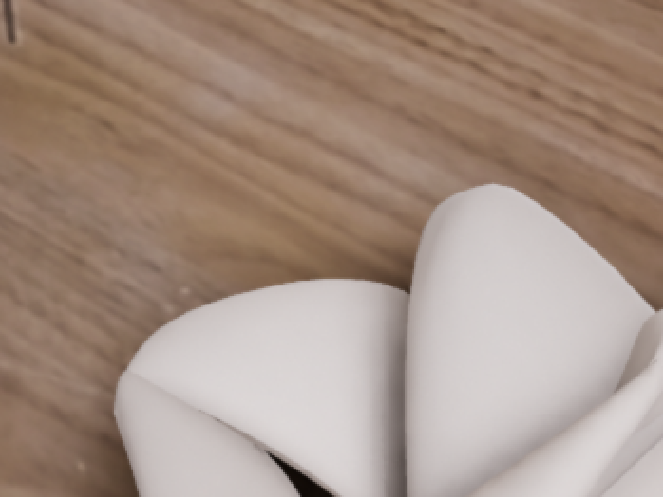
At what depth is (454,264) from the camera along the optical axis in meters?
0.186

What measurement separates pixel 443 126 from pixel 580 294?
0.081m

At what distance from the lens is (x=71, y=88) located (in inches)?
10.64

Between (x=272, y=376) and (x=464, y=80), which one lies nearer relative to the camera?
(x=272, y=376)

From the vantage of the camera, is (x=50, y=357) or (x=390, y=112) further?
(x=390, y=112)

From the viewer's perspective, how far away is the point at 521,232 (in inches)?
7.61

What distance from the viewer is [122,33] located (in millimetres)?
276

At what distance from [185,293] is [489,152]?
6.8cm

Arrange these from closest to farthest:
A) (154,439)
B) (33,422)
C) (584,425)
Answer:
(584,425), (154,439), (33,422)

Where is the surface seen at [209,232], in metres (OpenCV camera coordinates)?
(-0.025, -0.003, 0.251)

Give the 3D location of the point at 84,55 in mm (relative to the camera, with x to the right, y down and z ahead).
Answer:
(-54, -43, 274)

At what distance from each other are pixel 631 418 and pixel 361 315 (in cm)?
6.2

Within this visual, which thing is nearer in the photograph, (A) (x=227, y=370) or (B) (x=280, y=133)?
(A) (x=227, y=370)

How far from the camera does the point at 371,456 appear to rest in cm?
18.7

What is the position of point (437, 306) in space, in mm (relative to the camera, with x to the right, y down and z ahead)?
(15, 8, 181)

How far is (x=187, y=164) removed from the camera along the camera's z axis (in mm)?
259

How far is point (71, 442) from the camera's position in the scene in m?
0.231

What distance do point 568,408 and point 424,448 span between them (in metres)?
0.021

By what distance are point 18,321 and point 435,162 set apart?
0.294ft

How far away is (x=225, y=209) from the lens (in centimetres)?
25.3

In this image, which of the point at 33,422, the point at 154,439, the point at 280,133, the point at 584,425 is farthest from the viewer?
the point at 280,133

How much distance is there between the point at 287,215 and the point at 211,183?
0.70 inches

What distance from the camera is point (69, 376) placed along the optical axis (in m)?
0.238
